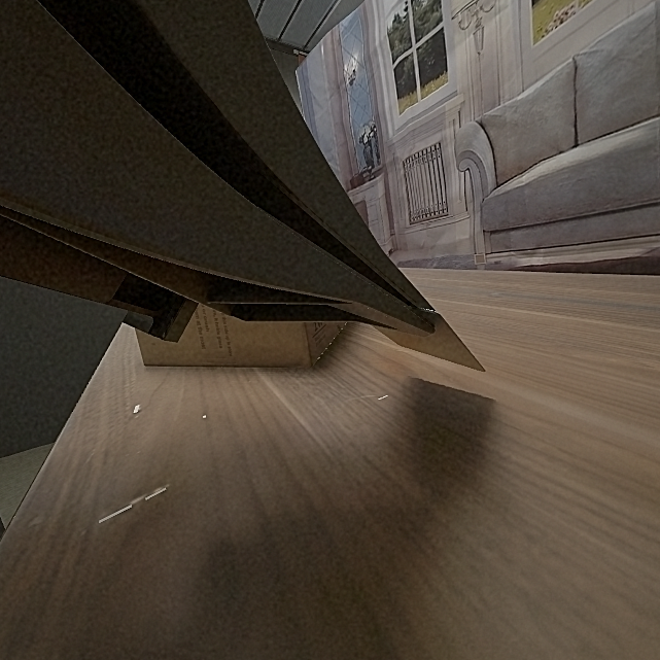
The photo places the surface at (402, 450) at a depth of 12.8 centimeters.
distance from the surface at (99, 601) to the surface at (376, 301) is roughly 11.0 centimeters
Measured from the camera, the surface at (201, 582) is 8.9 centimeters away.
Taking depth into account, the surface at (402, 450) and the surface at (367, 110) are 108.6 centimeters apart.
